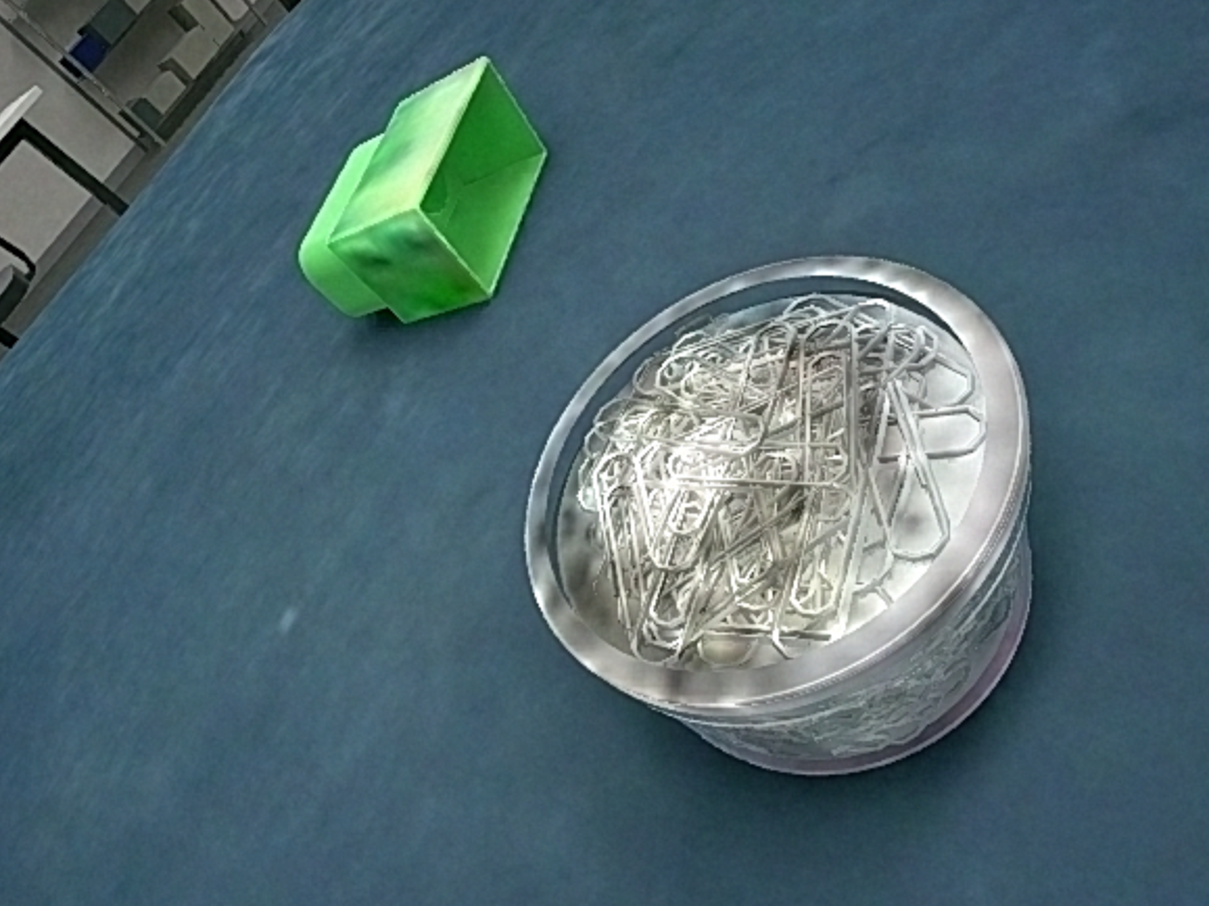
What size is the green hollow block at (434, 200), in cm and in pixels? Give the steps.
Actual size ≈ 7.6 cm
Edges: (374, 311), (501, 79)
Size in pixels = √((501 − 374)² + (311 − 79)²) = 264 px
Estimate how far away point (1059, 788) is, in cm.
8.1
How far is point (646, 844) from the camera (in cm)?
10.3
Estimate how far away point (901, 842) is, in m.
0.09
